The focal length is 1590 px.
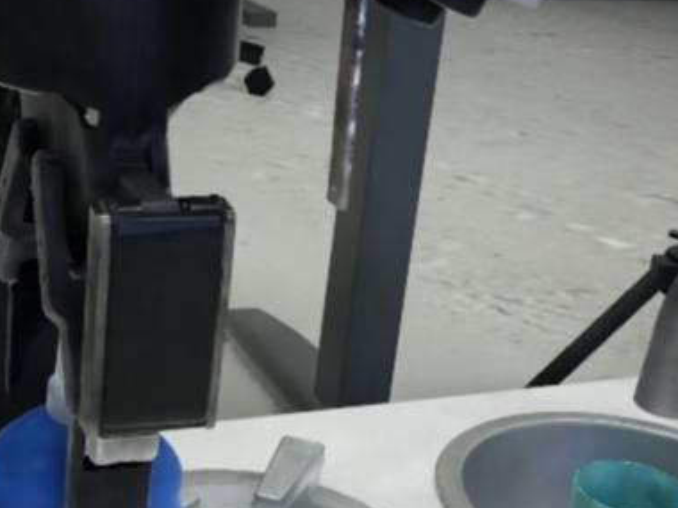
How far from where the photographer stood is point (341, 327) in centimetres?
161.9

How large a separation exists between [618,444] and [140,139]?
0.392 metres

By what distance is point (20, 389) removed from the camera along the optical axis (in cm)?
48.6

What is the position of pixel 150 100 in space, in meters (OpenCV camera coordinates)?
(-0.046, -0.037, 0.387)

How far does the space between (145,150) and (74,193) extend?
22mm

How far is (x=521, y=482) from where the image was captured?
2.332ft

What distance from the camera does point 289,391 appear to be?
68.10 inches

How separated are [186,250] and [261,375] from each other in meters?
1.455

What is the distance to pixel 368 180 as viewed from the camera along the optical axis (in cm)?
155.4

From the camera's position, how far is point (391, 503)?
0.630 metres

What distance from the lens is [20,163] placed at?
1.407ft

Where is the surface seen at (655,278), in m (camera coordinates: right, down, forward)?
(0.223, 0.018, 1.132)

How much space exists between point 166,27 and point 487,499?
0.367 m

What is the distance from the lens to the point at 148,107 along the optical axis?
0.388 m

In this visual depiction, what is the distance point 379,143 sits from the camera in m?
1.542

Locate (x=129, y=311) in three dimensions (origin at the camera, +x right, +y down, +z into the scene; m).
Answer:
(-0.049, 0.013, 0.369)
